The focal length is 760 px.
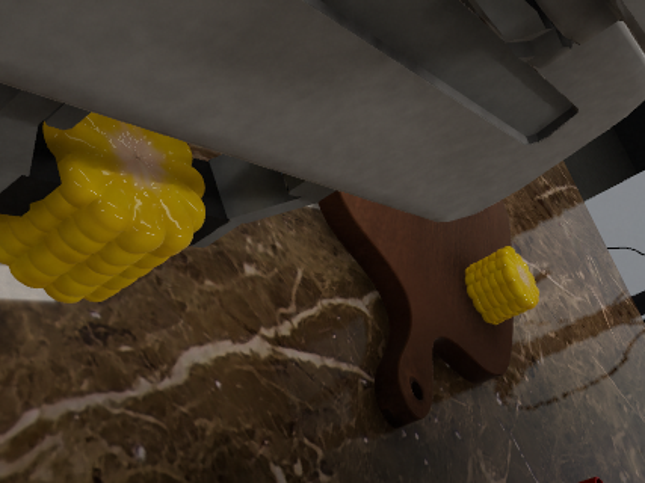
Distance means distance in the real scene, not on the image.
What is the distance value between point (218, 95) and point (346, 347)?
0.288 meters

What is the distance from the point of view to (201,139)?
142mm

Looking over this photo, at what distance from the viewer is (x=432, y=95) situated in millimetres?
155

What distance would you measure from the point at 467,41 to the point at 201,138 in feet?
0.177

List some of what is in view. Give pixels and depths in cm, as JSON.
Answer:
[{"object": "yellow corn chunk", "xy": [514, 287], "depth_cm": 50.1}]

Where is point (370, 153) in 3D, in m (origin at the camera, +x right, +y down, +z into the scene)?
(0.011, -0.020, 0.169)

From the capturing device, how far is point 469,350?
0.479 meters

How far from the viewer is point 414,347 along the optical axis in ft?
1.394

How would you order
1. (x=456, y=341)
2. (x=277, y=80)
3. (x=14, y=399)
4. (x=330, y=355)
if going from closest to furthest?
(x=277, y=80) < (x=14, y=399) < (x=330, y=355) < (x=456, y=341)

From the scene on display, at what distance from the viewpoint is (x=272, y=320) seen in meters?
0.365

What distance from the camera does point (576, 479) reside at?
22.15 inches

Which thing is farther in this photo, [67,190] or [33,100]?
[67,190]

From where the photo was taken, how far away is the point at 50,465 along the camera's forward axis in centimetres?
24.1

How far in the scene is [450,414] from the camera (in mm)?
459

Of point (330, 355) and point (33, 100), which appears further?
point (330, 355)

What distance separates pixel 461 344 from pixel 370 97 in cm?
34.8

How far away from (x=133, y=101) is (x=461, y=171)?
99mm

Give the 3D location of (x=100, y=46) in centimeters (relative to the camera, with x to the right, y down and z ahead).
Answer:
(-3.1, -2.8, 10.9)
